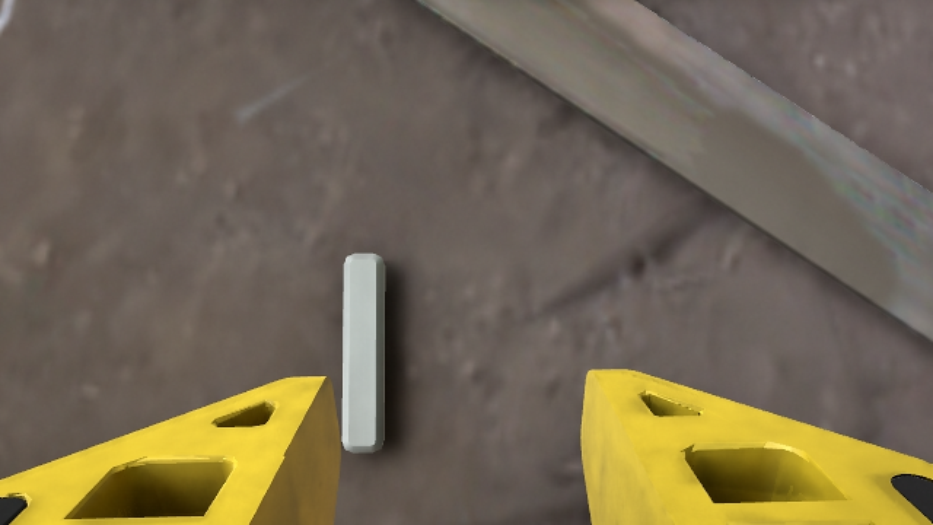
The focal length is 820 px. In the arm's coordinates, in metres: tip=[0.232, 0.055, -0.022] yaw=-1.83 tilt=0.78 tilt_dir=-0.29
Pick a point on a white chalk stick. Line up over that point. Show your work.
White chalk stick: at (362, 293)
Where the gripper would land: (452, 401)
Gap right in the picture ≈ -0.015 m
Gap up in the picture ≈ 0.019 m
Picture right, in the arm's axes = (cos(yaw), sin(yaw)) = (cos(-1.83), sin(-1.83)) = (-0.256, -0.967)
Picture up, in the arm's axes = (-sin(yaw), cos(yaw)) = (0.967, -0.256)
Move = gap right × picture right + gap up × picture up = -0.015 × (-0.256, -0.967) + 0.019 × (0.967, -0.256) = (0.022, 0.010) m
Target = tip + move = (0.232, 0.055) + (0.022, 0.010) = (0.254, 0.065) m
Length of the move = √(0.022² + 0.010²) = 0.024 m
Lined up to begin with (within 0.02 m)? 0.024 ≥ 0.02, so no
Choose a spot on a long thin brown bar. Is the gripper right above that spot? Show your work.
Long thin brown bar: at (613, 53)
Where the gripper would land: (452, 401)
Gap right in the picture ≈ 0.032 m
Gap up in the picture ≈ 0.064 m
Picture right, in the arm's axes = (cos(yaw), sin(yaw)) = (cos(-1.83), sin(-1.83)) = (-0.256, -0.967)
Picture up, in the arm's axes = (-sin(yaw), cos(yaw)) = (0.967, -0.256)
Move = gap right × picture right + gap up × picture up = 0.032 × (-0.256, -0.967) + 0.064 × (0.967, -0.256) = (0.054, -0.047) m
Target = tip + move = (0.232, 0.055) + (0.054, -0.047) = (0.286, 0.008) m
Length of the move = √(0.054² + (-0.047)²) = 0.072 m
Lined up (within 0.02 m)? 0.072 ≥ 0.02, so no
